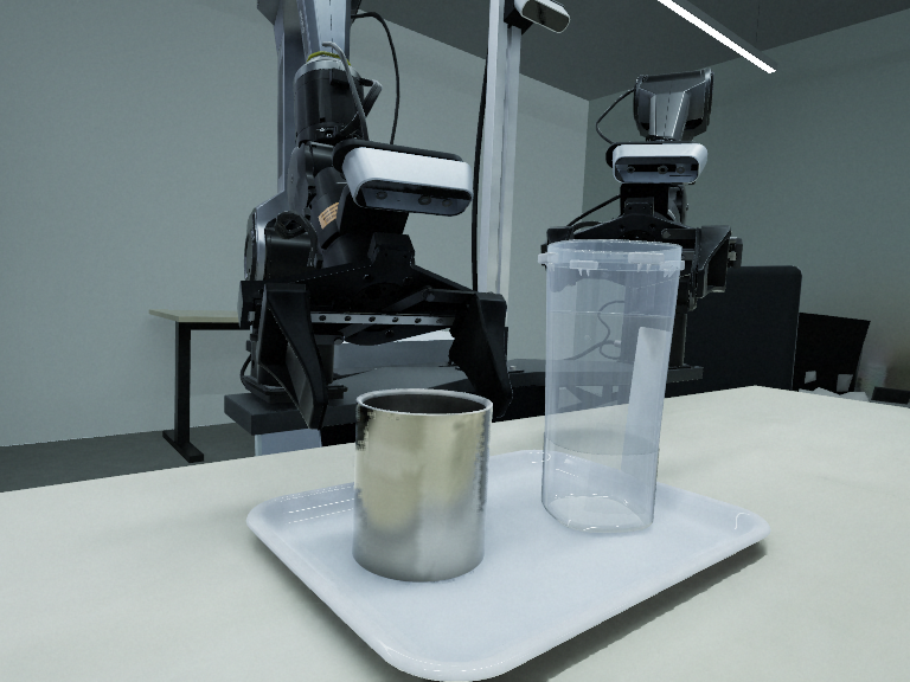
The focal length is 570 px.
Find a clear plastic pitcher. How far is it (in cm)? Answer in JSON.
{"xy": [604, 482], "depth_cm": 32.8}
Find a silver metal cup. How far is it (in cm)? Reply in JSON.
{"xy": [434, 480], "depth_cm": 26.4}
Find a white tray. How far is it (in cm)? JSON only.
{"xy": [494, 634], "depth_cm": 23.0}
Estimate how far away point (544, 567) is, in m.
0.289
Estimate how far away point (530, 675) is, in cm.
21.0
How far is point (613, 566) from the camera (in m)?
0.294
